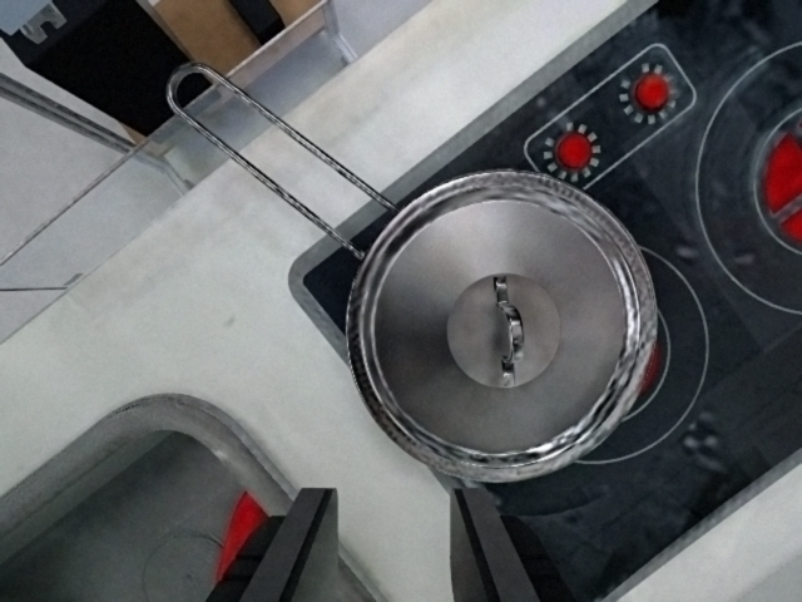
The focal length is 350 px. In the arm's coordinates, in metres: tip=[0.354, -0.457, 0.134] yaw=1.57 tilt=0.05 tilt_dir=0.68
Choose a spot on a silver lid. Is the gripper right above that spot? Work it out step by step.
Silver lid: pixel (485, 365)
Spot straight below the gripper: (391, 412)
Error right in the picture ≈ 0.029 m
Error up in the picture ≈ 0.026 m
Picture right, in the arm's axes = (cos(yaw), sin(yaw)) = (cos(1.57), sin(1.57)) = (0.001, 1.000)
Picture up, in the arm's axes = (-sin(yaw), cos(yaw)) = (-1.000, 0.001)
Move = error right · picture right + error up · picture up = 0.029 · (0.001, 1.000) + 0.026 · (-1.000, 0.001) = (-0.026, 0.029) m
Goal = tip + move = (0.354, -0.457) + (-0.026, 0.029) = (0.328, -0.428) m
Distance to move = √((-0.026)² + 0.029²) = 0.039 m
Lined up (within 0.02 m)? 0.039 ≥ 0.02, so no
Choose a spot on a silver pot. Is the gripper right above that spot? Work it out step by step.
Silver pot: pixel (199, 127)
Spot straight below the gripper: (391, 412)
Error right in the picture ≈ -0.055 m
Error up in the picture ≈ 0.097 m
Picture right, in the arm's axes = (cos(yaw), sin(yaw)) = (cos(1.57), sin(1.57)) = (0.001, 1.000)
Picture up, in the arm's axes = (-sin(yaw), cos(yaw)) = (-1.000, 0.001)
Move = error right · picture right + error up · picture up = -0.055 · (0.001, 1.000) + 0.097 · (-1.000, 0.001) = (-0.097, -0.055) m
Goal = tip + move = (0.354, -0.457) + (-0.097, -0.055) = (0.257, -0.512) m
Distance to move = √((-0.097)² + (-0.055)²) = 0.112 m
Lined up (within 0.02 m)? 0.112 ≥ 0.02, so no
